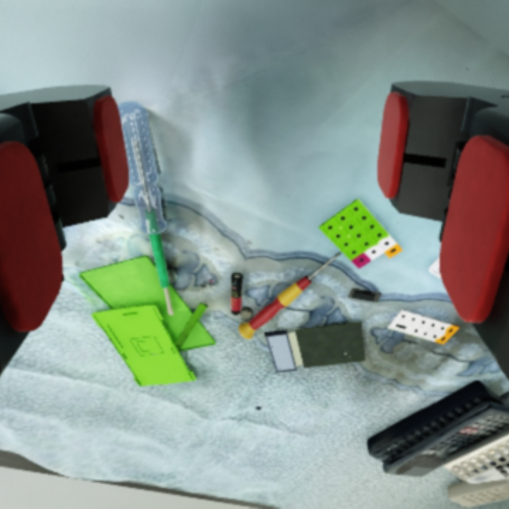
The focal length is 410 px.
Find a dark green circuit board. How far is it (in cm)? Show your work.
Pixel: (351, 348)
Edges: (270, 352), (363, 342)
Size in the image = √((363 - 270)² + (352 - 342)²) = 94 px
True size ≈ 9.3 cm
Distance from the camera = focal length · true size / size in the image = 410 · 9.3 / 94 = 40.6 cm
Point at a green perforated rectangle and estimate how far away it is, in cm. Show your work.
Pixel: (364, 238)
Edges: (343, 253), (378, 222)
Size in the image = √((378 - 343)² + (253 - 222)²) = 47 px
True size ≈ 3.8 cm
Distance from the camera = focal length · true size / size in the image = 410 · 3.8 / 47 = 33.1 cm
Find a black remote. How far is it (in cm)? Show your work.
Pixel: (382, 450)
Edges: (369, 450), (493, 391)
Size in the image = √((493 - 369)² + (450 - 391)²) = 137 px
True size ≈ 15.9 cm
Distance from the camera = focal length · true size / size in the image = 410 · 15.9 / 137 = 47.6 cm
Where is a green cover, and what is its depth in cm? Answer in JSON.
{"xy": [137, 323], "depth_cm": 38.2}
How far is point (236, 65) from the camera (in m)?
0.26
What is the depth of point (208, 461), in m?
0.54
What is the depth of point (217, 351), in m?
0.42
